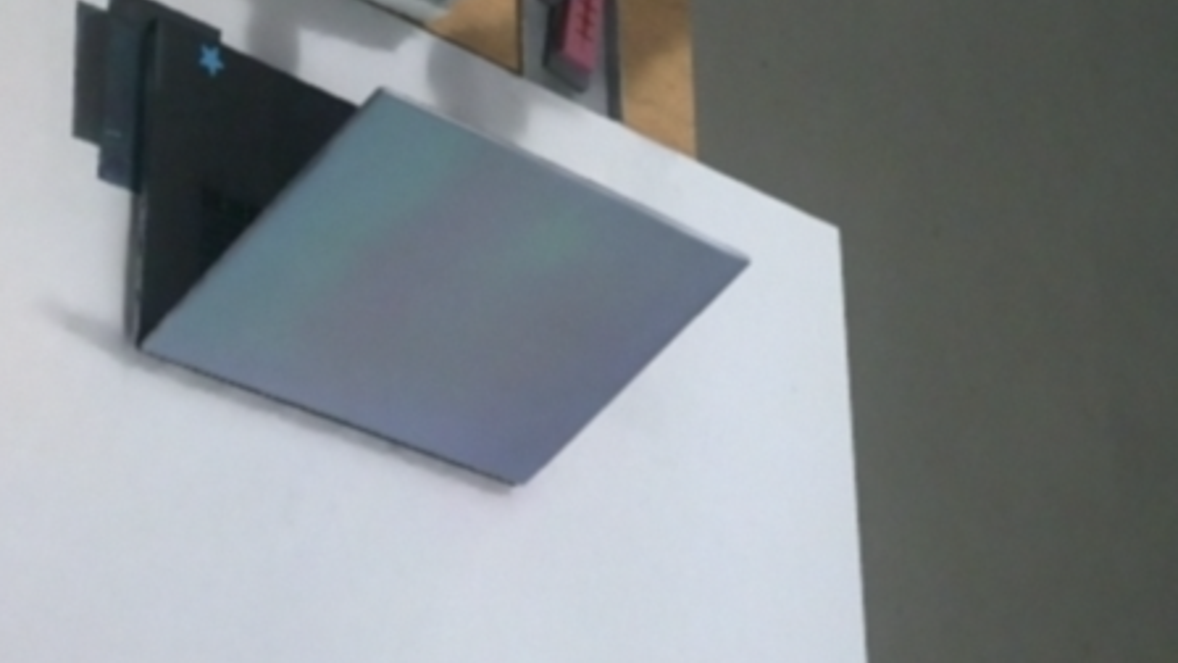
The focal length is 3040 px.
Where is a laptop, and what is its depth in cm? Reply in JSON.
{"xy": [408, 203], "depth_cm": 198.9}
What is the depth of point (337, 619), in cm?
208.5
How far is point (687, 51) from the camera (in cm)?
264.6
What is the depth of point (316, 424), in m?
2.125
